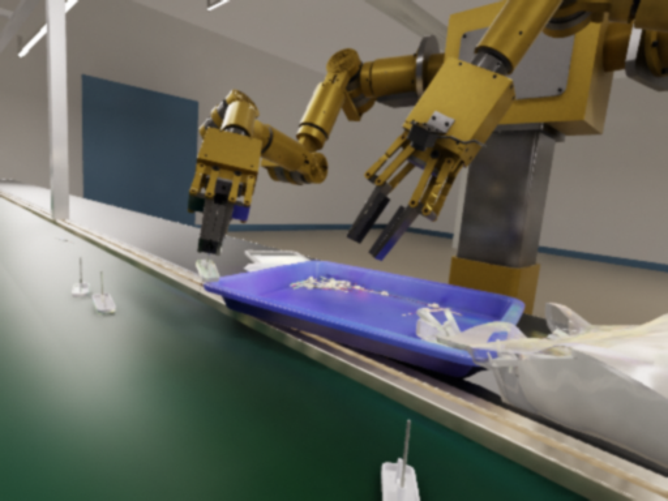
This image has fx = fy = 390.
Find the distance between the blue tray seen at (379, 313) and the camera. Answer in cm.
50.1
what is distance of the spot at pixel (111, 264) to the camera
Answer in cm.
72.9
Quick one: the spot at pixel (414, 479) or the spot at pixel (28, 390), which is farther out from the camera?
spot at pixel (28, 390)
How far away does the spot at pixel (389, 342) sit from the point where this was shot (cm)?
34.2
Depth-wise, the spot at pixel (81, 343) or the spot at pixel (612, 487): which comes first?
spot at pixel (612, 487)
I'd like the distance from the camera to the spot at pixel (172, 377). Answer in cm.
33.4
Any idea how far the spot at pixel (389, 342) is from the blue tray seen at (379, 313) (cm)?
16.0
